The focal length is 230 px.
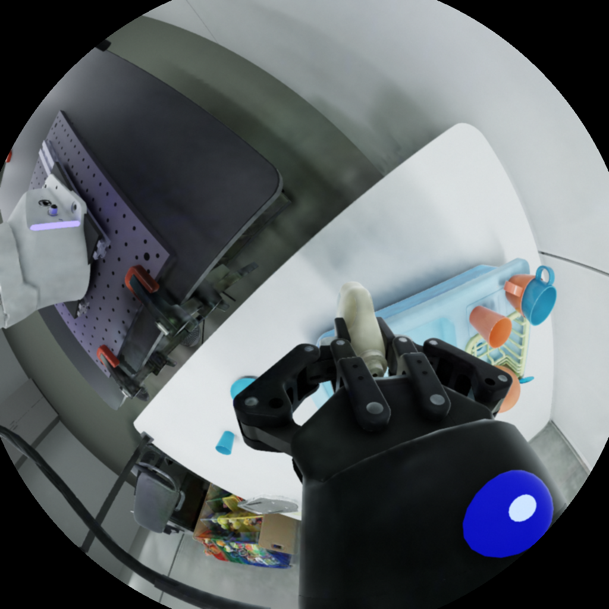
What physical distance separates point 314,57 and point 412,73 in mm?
362

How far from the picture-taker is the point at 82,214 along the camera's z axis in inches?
7.03

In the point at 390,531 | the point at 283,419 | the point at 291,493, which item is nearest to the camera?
the point at 390,531

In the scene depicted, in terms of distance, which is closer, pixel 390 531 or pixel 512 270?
pixel 390 531

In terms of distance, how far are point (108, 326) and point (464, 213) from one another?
59.8cm

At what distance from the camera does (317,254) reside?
0.34 meters

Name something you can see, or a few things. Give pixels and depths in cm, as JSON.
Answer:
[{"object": "yellow-green dish rack", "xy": [473, 339], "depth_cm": 25.7}, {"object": "blue cup", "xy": [535, 294], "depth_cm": 17.0}, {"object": "orange tumbler", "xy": [483, 319], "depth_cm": 21.7}, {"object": "orange cup", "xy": [512, 291], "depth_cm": 19.8}]

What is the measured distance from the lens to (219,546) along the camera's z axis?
87.9 cm

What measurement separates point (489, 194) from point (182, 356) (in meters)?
1.50

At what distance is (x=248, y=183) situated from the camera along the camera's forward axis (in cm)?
20.3

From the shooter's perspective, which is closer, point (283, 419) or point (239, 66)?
point (283, 419)

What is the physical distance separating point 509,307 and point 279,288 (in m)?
0.36

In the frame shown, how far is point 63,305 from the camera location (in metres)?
0.26

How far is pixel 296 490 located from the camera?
0.60 meters

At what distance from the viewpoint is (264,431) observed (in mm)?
77

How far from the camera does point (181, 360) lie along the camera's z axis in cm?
122.9

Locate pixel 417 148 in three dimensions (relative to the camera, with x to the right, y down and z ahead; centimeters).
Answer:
(30.8, -42.5, 47.2)

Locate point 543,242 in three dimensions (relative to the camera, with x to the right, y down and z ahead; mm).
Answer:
(481, -125, 267)
